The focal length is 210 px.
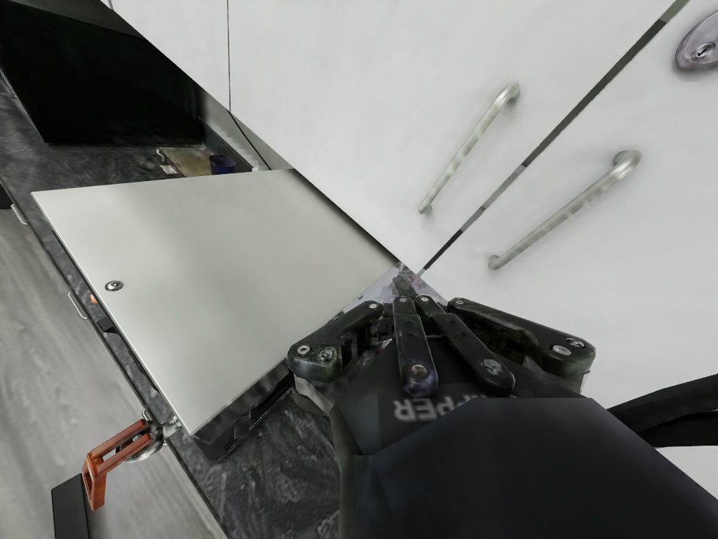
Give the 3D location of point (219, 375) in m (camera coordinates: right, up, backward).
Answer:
(-0.088, -0.067, -0.133)

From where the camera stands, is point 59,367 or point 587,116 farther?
point 59,367

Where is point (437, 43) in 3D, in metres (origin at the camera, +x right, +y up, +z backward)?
(0.062, 0.179, -0.167)

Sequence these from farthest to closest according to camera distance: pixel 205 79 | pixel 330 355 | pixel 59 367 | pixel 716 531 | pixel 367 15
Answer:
pixel 59 367 → pixel 205 79 → pixel 367 15 → pixel 330 355 → pixel 716 531

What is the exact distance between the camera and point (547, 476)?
0.03 m

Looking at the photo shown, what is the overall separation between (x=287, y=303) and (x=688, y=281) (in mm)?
290

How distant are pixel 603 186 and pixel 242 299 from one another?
0.26m

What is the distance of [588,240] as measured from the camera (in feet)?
0.54

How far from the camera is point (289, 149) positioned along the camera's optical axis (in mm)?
304

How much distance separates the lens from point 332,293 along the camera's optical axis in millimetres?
206

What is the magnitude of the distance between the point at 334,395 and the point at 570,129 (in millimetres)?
223

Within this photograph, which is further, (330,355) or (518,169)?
(518,169)

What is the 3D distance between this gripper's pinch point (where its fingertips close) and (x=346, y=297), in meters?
0.06

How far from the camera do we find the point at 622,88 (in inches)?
5.03

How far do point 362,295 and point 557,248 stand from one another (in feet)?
0.59

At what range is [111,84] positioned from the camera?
27.42 inches

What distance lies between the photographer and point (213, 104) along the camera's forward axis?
88.5cm

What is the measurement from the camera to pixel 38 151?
0.66 m

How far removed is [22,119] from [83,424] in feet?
3.90

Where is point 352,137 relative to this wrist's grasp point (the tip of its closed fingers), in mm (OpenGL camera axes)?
(-41, 166, -69)

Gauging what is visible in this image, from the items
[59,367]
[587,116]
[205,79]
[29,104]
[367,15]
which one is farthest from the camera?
[59,367]

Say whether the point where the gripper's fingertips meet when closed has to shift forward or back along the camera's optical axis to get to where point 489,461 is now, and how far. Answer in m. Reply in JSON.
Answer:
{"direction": "back", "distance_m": 0.140}

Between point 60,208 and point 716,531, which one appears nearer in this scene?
point 716,531

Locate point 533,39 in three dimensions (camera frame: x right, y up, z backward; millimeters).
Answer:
(115, 152, -139)

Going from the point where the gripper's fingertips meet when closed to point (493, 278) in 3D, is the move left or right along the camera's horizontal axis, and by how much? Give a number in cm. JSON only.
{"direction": "right", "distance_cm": 10.5}

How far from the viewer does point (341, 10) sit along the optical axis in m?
0.20

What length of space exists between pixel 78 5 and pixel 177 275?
1185 mm
